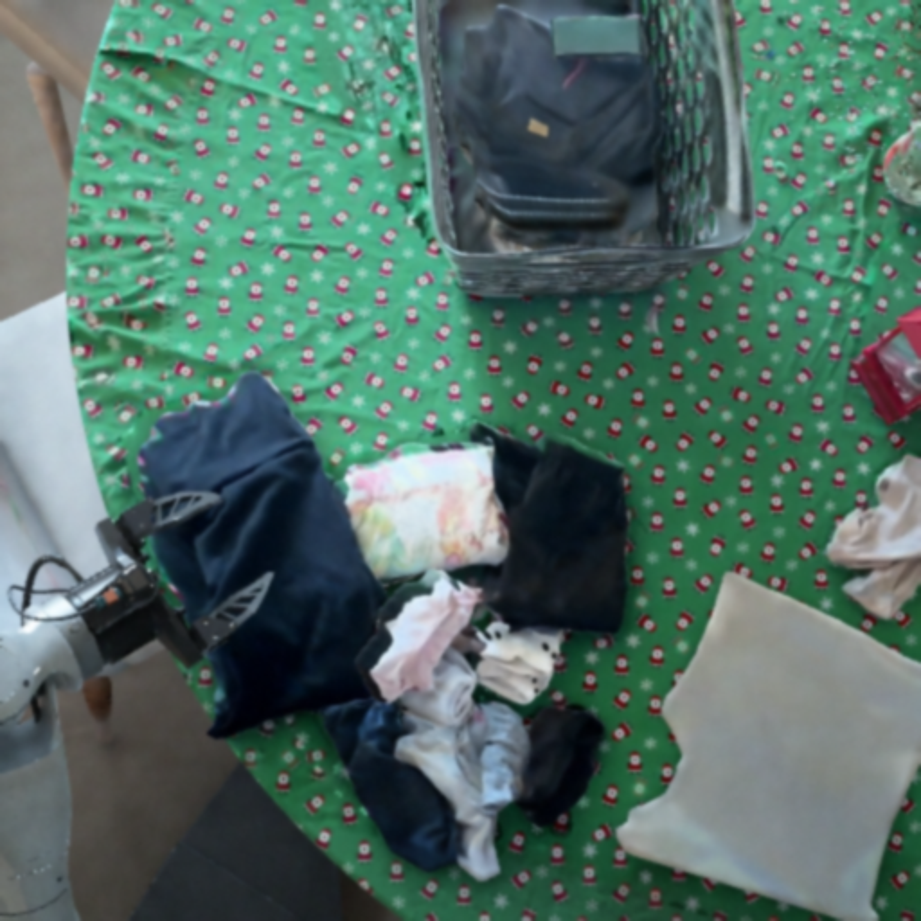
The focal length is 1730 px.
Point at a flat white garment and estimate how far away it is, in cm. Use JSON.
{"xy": [842, 747], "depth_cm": 182.7}
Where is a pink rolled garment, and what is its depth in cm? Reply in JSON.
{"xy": [430, 603], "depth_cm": 174.3}
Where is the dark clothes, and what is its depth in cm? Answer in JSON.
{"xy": [554, 164], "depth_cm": 182.8}
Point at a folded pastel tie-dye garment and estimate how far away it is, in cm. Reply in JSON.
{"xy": [387, 500], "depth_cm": 178.5}
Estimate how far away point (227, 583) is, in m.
1.746
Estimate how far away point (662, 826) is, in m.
1.789
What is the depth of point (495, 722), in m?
1.763
